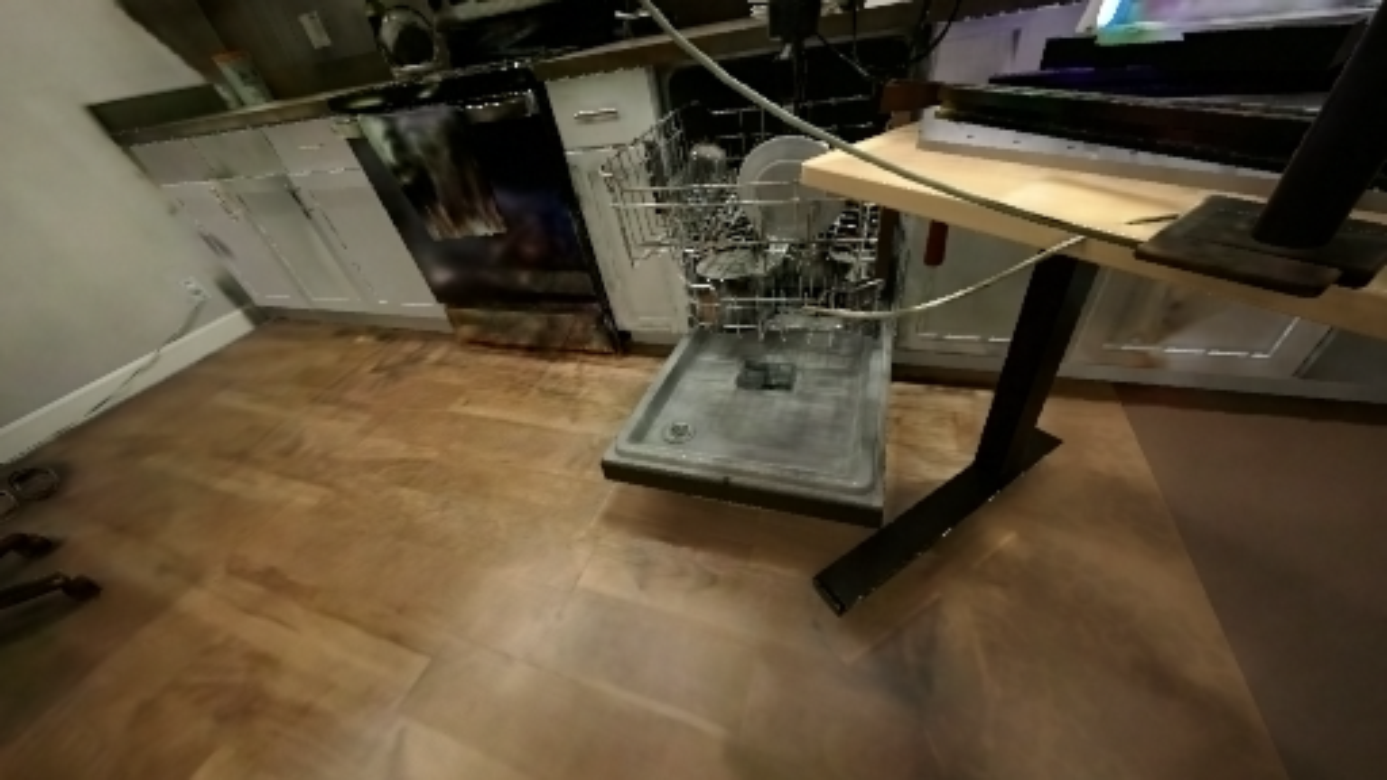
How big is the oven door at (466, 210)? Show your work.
Physical span ≈ 66.4 cm
Endpoints: (433, 103), (496, 305)
Span in pixels = sqrt((496 - 433)^2 + (305 - 103)^2) = 212 px
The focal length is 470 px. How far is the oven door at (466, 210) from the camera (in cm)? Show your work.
Depth = focal length * physical span / span in pixels = 470 * 66.4 / 212 = 147.2 cm
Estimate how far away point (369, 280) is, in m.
2.02
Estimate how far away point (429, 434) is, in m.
1.57
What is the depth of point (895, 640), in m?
0.88
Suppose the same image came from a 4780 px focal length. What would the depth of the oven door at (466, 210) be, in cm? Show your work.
Depth = focal length * physical span / span in pixels = 4780 * 66.4 / 212 = 1497.1 cm
